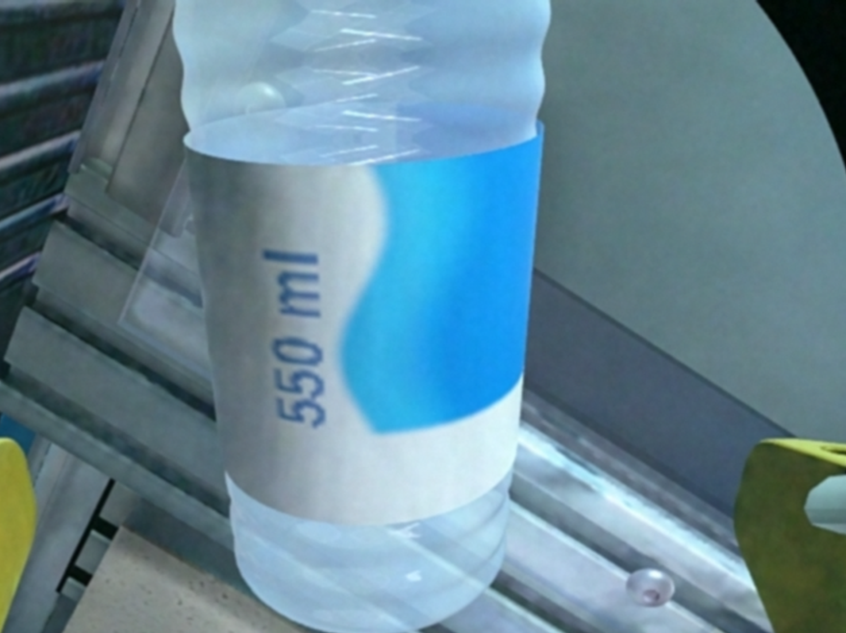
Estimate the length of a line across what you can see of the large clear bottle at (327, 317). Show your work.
Real span ≈ 5.9 cm
Edges: (204, 317), (528, 317)
Apparent span = 528 - 204 = 324 px
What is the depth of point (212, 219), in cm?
13.4
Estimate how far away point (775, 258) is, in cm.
17.1
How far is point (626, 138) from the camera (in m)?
0.167
